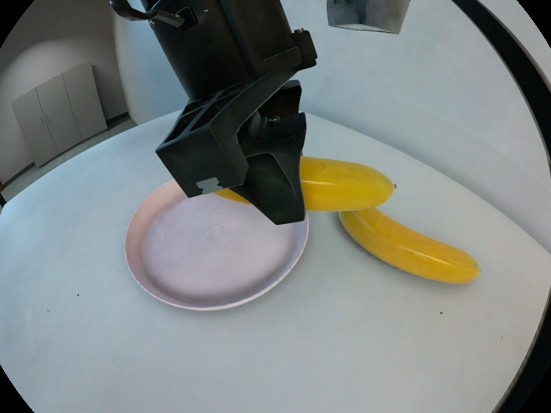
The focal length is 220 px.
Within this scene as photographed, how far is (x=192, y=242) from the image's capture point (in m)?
0.203

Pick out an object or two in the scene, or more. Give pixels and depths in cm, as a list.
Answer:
- yellow banana (350, 193): 13.4 cm

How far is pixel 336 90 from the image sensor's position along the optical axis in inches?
15.86

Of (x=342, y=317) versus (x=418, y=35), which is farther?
(x=418, y=35)

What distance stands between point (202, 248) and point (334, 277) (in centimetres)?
12.5

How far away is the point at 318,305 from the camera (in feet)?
0.528

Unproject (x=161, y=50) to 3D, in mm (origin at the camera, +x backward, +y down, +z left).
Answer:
(-937, -917, 670)

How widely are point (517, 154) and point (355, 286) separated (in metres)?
0.348

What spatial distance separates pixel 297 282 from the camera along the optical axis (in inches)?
6.97

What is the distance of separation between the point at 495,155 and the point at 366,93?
0.264 meters

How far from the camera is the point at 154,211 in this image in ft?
0.750

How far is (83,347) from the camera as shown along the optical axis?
11.0 centimetres

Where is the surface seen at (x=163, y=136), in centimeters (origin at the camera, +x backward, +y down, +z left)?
(-40.3, -14.8, 23.6)

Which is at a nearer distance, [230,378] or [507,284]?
[230,378]

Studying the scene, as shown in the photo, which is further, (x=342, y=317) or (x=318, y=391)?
(x=342, y=317)

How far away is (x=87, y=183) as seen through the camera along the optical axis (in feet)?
0.941

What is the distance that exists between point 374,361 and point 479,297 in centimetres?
14.5

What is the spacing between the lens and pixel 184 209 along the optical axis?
0.237m
